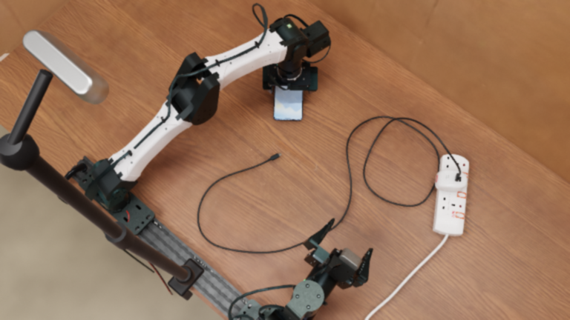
Which one is more distant from the lens: the white charger plug at <443, 176> or pixel <146, 309>?
(A) pixel <146, 309>
(B) the white charger plug at <443, 176>
Answer:
A
Give the depth of the white socket strip at <448, 218> relative to the camera.
(A) 1.4 meters
(B) 3.0 meters
(C) 2.0 meters
(D) 0.9 meters
Answer:
A
I'd like the distance from the camera to pixel <516, 181>.
(A) 1.4 meters
(B) 0.8 meters
Answer:
A
From where this photo was taken, how far away is pixel <378, 170>?
(A) 1.4 meters
(B) 0.4 meters
(C) 0.7 meters
Answer:
A
Which has more distance from the camera: pixel <331, 71> or pixel <42, 208>?
(A) pixel <331, 71>
(B) pixel <42, 208>
Answer:
B
please estimate depth for pixel <466, 252>
(A) 1.4 meters
(B) 0.2 meters
(C) 0.4 meters
(D) 0.8 meters
Answer:
A
Give an estimate of the distance between the white charger plug at <443, 176> and pixel <146, 309>.
(A) 0.2 meters
(B) 1.2 meters
(C) 0.6 meters
(D) 0.3 meters
Answer:
B
